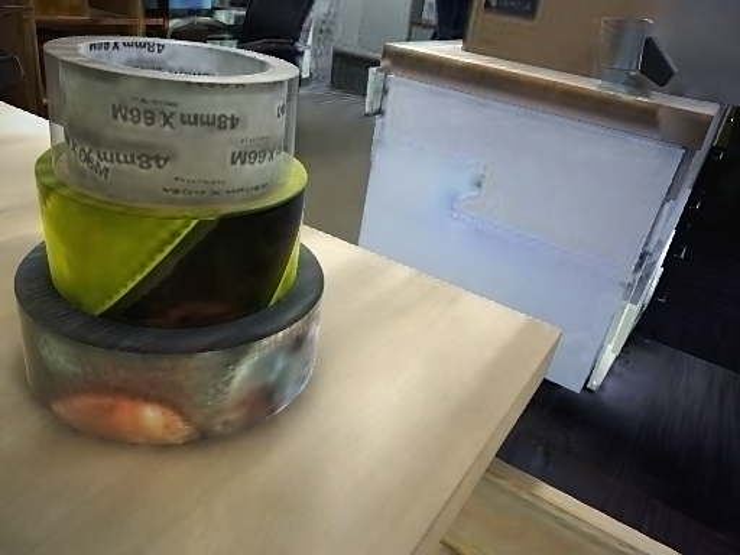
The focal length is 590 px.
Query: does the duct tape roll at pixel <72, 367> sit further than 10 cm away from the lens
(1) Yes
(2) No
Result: 1
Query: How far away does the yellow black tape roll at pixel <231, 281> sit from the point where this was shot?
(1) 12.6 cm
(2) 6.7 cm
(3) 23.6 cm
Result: 3
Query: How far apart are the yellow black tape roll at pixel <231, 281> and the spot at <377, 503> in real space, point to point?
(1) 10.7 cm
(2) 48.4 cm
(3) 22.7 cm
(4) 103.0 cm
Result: 1
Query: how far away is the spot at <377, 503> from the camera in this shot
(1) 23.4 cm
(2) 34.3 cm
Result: 1
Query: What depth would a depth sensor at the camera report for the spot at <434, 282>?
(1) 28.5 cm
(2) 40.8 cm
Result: 2
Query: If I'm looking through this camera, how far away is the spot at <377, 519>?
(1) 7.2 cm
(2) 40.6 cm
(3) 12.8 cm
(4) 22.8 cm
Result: 4
